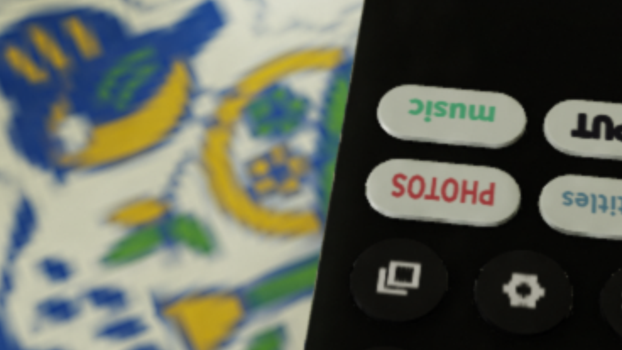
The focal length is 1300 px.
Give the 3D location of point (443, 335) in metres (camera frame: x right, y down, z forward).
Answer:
(0.011, 0.014, 0.112)

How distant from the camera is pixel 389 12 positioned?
0.13 meters

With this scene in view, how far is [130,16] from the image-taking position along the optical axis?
215mm

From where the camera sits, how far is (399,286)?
114 millimetres

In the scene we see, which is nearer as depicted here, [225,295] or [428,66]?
[428,66]

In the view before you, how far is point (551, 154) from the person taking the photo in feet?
0.40

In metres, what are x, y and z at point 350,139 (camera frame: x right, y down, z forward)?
(0.004, -0.003, 0.124)

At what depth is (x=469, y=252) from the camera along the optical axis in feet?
0.38

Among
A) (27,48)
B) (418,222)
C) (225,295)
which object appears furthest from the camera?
(27,48)

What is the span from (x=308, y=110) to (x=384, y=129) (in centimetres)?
7.7

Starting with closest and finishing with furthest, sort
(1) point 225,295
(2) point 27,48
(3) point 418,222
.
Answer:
(3) point 418,222
(1) point 225,295
(2) point 27,48

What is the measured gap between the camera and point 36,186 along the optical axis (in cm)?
19.8

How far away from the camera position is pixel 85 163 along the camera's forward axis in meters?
0.20

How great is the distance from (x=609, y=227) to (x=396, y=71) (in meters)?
0.03

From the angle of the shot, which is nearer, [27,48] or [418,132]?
[418,132]

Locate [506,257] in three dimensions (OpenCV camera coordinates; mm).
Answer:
(17, 7, 115)

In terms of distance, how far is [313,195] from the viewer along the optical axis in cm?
19.3

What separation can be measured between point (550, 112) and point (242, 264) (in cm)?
7.4

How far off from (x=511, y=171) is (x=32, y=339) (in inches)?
3.46

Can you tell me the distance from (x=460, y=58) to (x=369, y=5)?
0.038ft

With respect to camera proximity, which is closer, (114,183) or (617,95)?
(617,95)

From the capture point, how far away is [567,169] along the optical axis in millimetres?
121
